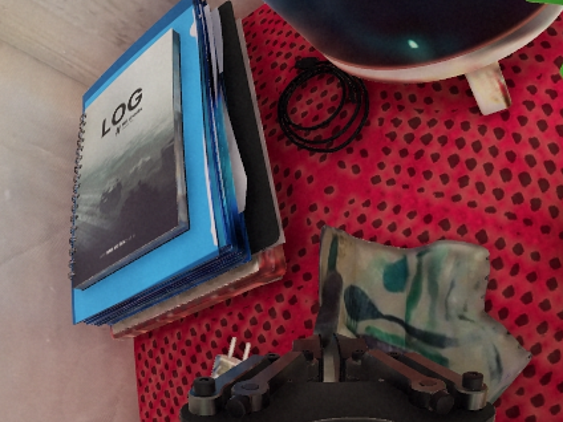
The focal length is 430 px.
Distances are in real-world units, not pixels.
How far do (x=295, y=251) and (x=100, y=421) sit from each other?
31.5 centimetres

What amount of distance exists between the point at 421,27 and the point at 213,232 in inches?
7.73

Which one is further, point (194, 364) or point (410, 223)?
point (194, 364)

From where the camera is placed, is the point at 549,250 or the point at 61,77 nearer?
the point at 549,250

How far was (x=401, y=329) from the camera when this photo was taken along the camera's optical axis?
10.88 inches

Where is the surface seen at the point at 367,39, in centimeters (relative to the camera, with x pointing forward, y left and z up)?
(24.2, -5.1, 10.3)

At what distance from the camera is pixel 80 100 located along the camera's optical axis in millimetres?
613

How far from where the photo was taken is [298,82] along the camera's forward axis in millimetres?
405

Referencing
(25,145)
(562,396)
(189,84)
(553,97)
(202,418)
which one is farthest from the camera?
(25,145)

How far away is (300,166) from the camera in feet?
1.259

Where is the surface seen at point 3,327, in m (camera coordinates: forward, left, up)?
(0.384, 0.298, -0.121)

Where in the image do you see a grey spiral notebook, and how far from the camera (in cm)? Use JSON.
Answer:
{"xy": [140, 167], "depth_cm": 37.2}

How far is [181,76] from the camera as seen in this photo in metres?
0.401

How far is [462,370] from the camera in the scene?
246mm

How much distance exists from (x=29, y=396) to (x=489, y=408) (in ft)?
1.462

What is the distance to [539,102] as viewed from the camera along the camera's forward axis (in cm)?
26.8

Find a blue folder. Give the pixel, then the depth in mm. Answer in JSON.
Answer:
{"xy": [161, 271], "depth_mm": 334}

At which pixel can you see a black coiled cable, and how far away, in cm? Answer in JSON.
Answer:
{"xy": [306, 74], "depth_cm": 40.2}

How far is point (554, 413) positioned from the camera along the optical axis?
207 mm

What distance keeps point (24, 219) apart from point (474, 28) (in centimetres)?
49.9
